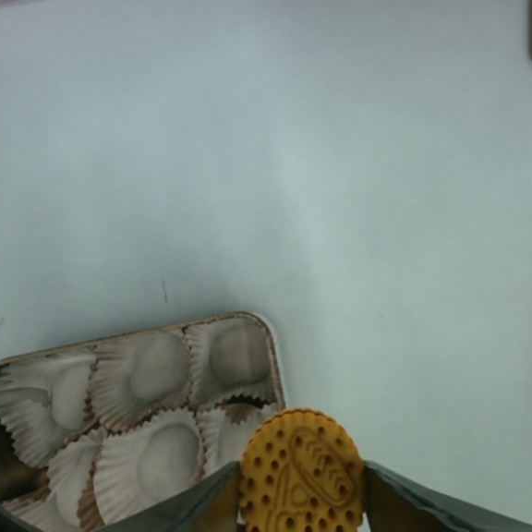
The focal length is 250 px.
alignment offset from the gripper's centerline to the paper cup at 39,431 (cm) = left 19, down 6
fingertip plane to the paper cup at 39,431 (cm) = 7
